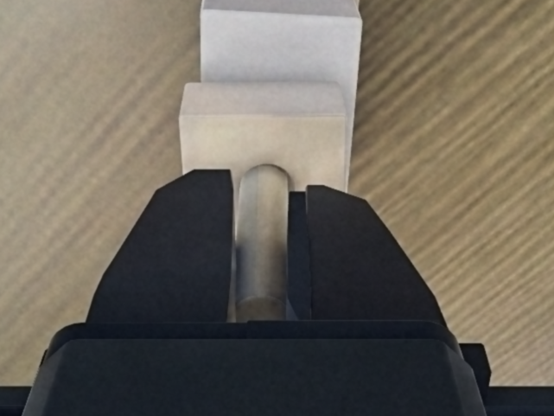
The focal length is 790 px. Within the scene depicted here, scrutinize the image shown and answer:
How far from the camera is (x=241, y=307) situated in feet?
0.366

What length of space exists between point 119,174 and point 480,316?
117mm

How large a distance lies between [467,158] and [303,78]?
79mm

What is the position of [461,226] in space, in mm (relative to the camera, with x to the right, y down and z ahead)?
(53, 5, 225)

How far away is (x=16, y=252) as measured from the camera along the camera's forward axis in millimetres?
225

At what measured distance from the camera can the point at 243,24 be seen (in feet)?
0.473

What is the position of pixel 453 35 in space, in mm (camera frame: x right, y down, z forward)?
(43, -43, 194)

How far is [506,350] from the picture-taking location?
0.824ft

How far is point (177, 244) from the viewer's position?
0.329ft

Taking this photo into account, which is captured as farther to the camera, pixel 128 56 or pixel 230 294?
pixel 128 56

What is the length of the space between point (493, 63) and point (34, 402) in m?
0.173

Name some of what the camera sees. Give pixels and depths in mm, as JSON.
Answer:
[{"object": "white block", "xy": [297, 19], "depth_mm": 144}]

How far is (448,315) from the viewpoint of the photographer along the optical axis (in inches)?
9.55

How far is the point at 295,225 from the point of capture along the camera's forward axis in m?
0.107

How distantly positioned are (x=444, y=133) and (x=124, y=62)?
0.278 feet

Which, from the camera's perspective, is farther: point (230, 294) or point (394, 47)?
point (394, 47)

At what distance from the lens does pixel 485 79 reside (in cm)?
20.1

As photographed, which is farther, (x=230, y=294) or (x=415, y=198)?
(x=415, y=198)
